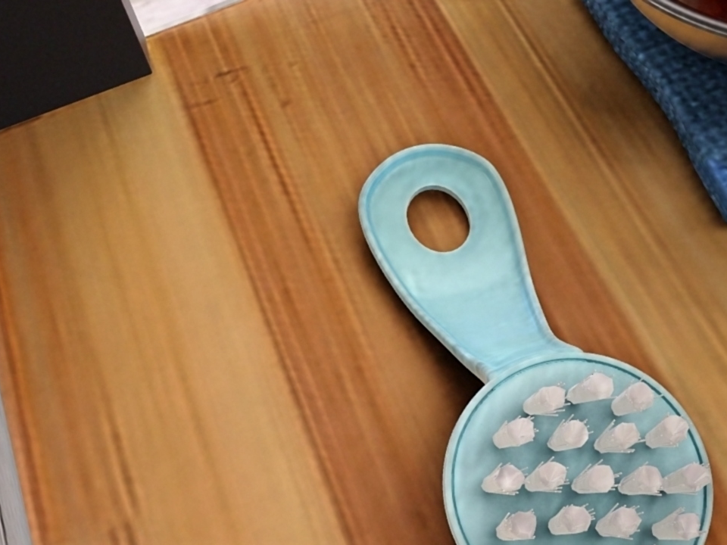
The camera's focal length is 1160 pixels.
- Depth order question: does the light blue brush at pixel (x=578, y=438) come after the spot at (x=706, y=440) going away from the camera?
= no
- How far apart, point to point, are the spot at (x=471, y=358) and the light blue brush at pixel (x=578, y=438), in cm? Number only.
= 3.1
- What is the depth value of the spot at (x=437, y=184), in cm? Number only.
= 22.3
- How much farther than the spot at (x=563, y=456) is the spot at (x=574, y=275) from the camera, in cm? Number only.
= 3.7
